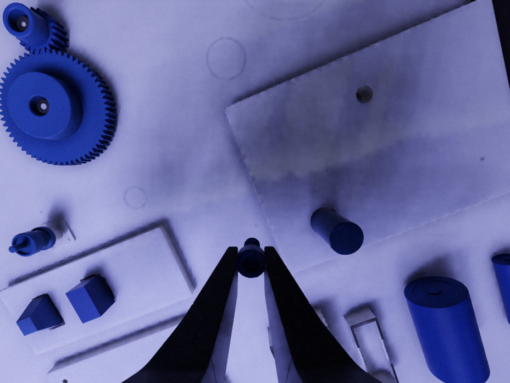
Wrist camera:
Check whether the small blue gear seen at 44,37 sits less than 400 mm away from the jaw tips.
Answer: yes
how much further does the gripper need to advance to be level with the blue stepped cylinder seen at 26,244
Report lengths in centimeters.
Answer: 2.1 cm
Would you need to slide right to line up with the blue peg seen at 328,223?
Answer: yes
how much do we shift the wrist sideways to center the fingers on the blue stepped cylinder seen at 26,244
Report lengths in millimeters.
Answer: left by 123 mm
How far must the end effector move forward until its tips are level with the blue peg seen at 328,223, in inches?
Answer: 0.6 in
